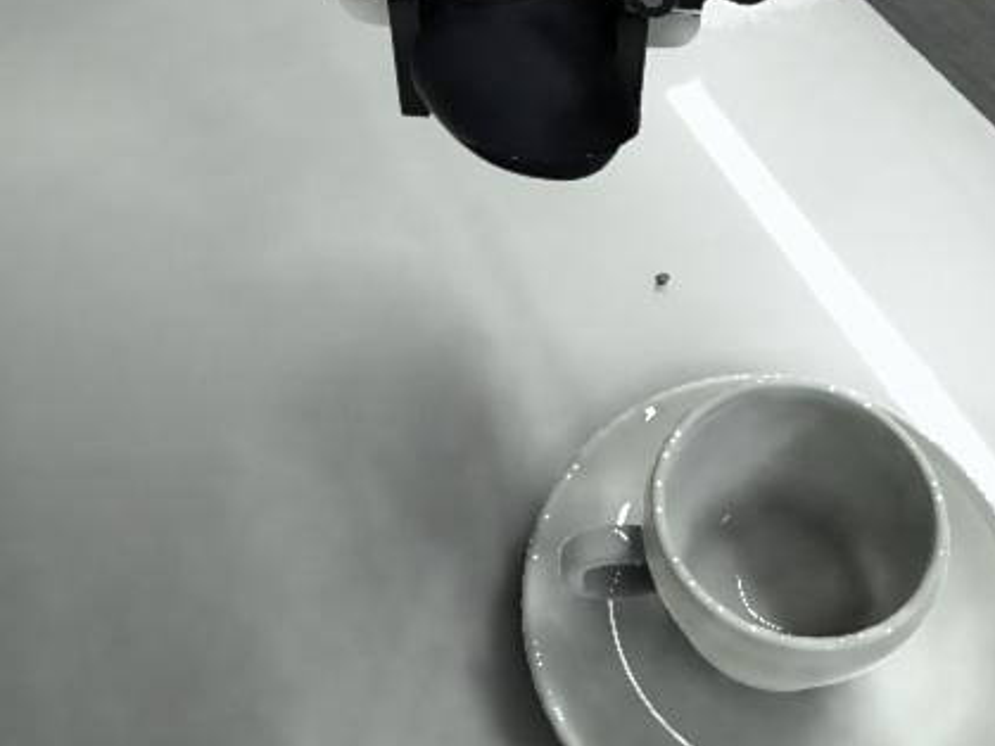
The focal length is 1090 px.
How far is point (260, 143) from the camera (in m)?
0.37
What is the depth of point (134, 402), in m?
0.30
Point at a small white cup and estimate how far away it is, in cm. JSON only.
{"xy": [820, 523], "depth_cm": 26.9}
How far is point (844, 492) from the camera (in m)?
0.26
